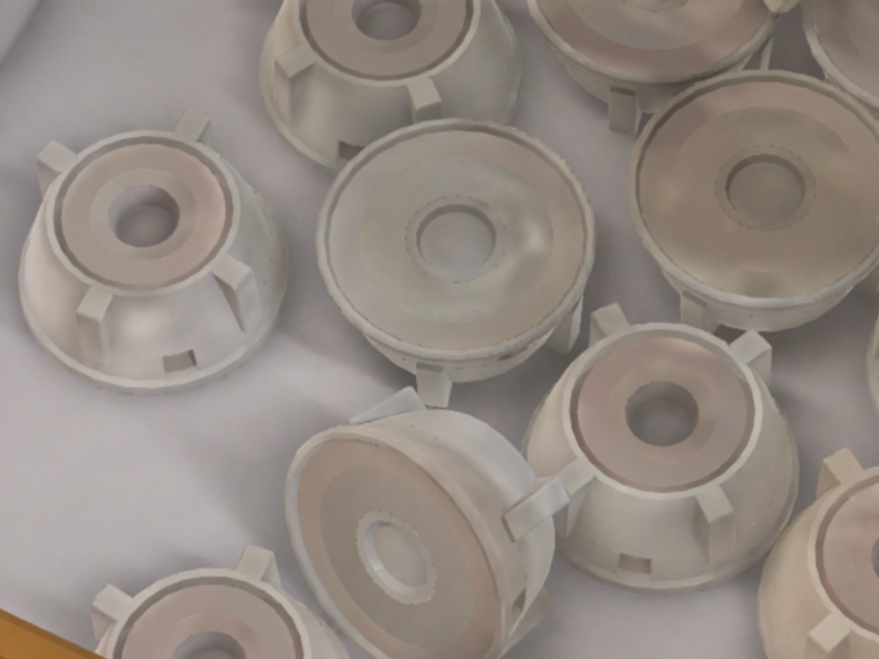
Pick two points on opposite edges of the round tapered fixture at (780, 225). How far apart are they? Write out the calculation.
Actual size ≈ 3.8 cm
Edges: (718, 75), (819, 317)
Size in pixels = √((819 − 718)² + (317 − 75)²) = 262 px
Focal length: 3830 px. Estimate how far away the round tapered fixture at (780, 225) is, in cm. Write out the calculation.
Depth = focal length × actual size / size in pixels = 3830 × 3.8 / 262 = 55.5 cm
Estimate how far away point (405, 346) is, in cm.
51.9
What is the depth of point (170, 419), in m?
0.534
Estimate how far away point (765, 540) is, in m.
0.522
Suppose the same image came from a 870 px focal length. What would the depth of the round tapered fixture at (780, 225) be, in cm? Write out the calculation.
Depth = focal length × actual size / size in pixels = 870 × 3.8 / 262 = 12.6 cm
